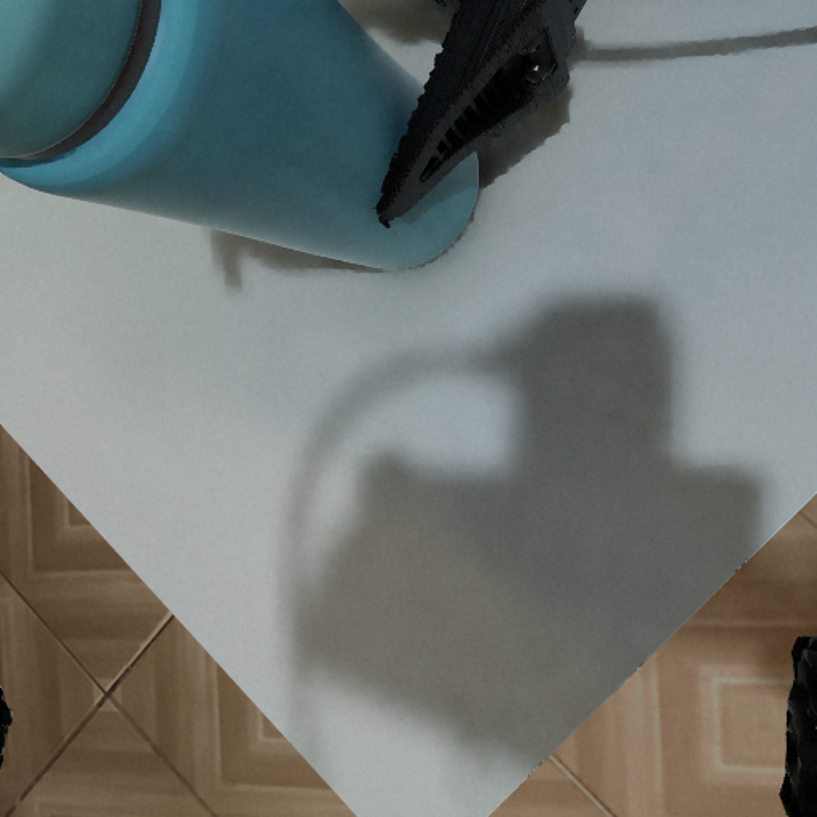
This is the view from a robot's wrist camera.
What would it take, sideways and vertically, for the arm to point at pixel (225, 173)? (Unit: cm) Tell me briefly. 4.0 cm left and 3.2 cm up.
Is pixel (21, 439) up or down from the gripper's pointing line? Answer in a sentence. For pointing at pixel (21, 439), the required vertical shift in gripper coordinates is down.
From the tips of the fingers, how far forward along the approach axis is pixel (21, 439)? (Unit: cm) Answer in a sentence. That'd be 30.6 cm.
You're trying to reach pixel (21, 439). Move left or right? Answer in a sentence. The answer is left.
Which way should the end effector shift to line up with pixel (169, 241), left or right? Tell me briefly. Looks like left.
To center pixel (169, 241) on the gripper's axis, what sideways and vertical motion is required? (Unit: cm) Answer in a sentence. Move the gripper 10.9 cm left and 3.4 cm down.
